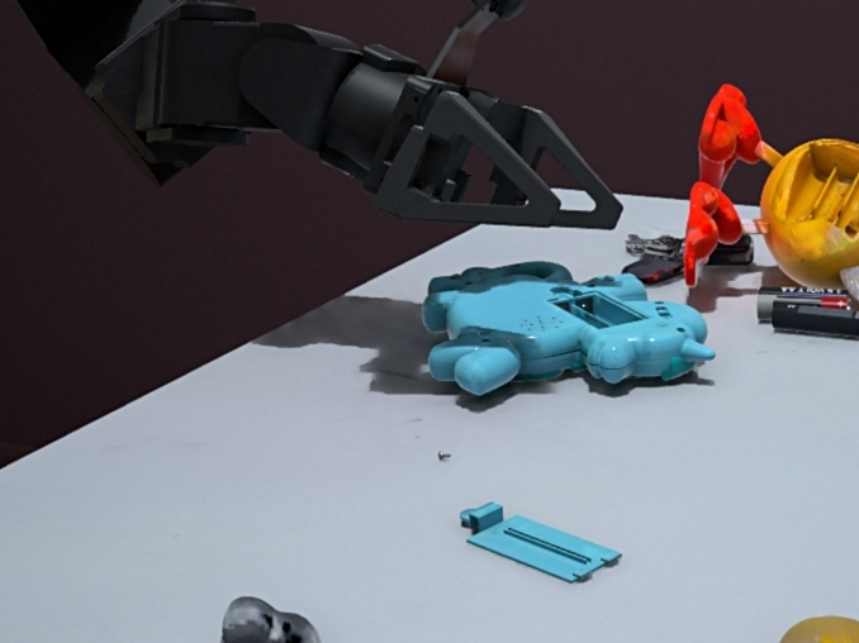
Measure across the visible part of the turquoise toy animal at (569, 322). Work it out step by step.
True size: about 13.2 cm
Endpoints: (447, 332), (697, 312)
Apparent size = sqrt((697 - 447)^2 + (332 - 312)^2) = 251 px
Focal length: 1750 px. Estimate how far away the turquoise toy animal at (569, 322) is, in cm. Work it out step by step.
Depth = focal length * true size / apparent size = 1750 * 13.2 / 251 = 92.0 cm
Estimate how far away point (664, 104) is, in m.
2.36
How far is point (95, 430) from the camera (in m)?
0.87
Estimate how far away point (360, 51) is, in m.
0.94
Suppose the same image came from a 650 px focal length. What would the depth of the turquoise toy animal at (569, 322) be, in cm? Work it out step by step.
Depth = focal length * true size / apparent size = 650 * 13.2 / 251 = 34.2 cm
